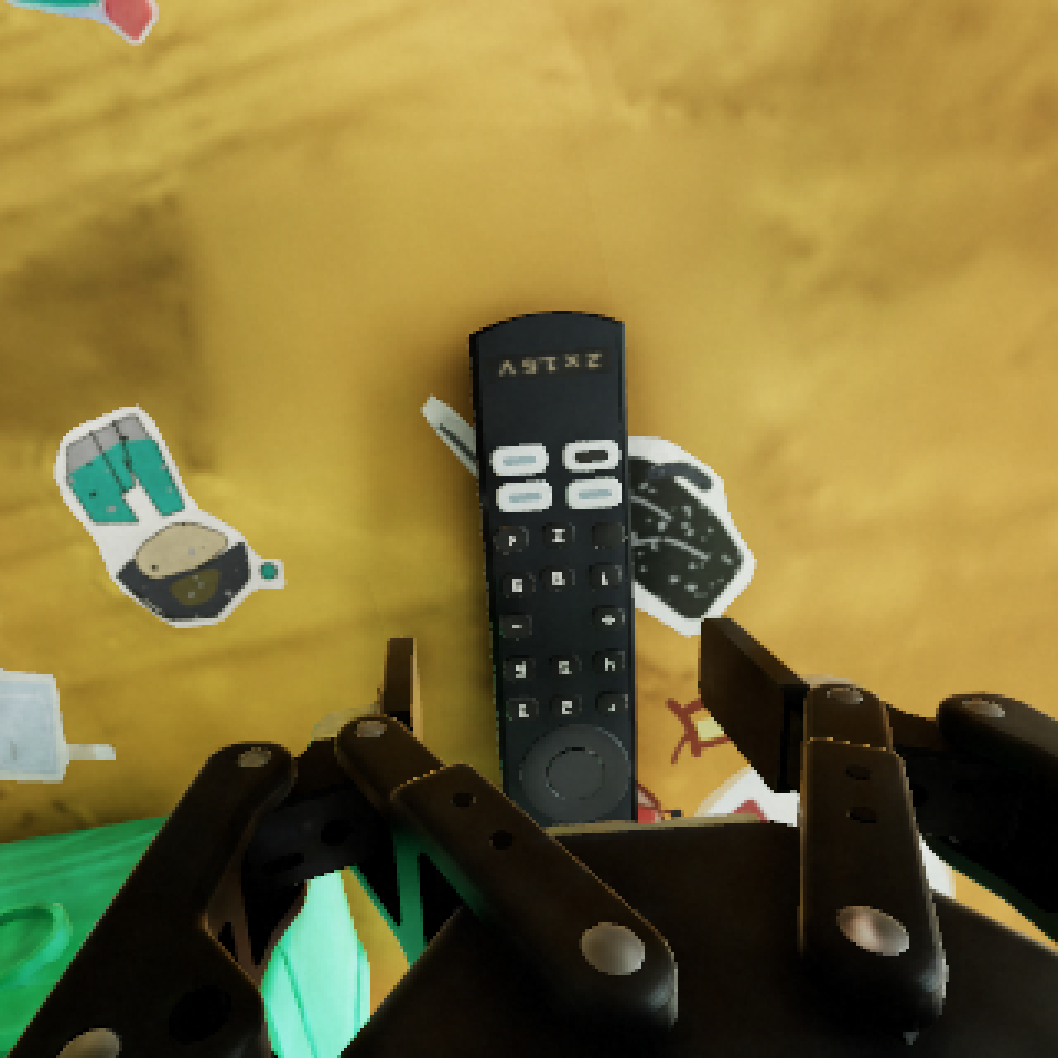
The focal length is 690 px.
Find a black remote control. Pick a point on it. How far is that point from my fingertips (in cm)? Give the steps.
Where the fingertips would meet: pixel (554, 655), depth ≈ 16.7 cm
Black remote control: pixel (520, 368), depth ≈ 15.8 cm
Ahead = object depth − fingertip depth = 15.8 − 16.7 = -0.9 cm
Right of the fingertips ≈ -0.9 cm
Down from the fingertips ≈ -6.7 cm
Straight-line distance = √(ahead² + right² + down²) = √((-0.9)² + (-0.9)² + (-6.7)²) = 6.8 cm
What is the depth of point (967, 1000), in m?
0.07
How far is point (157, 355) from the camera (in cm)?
17.2
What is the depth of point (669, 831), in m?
0.09
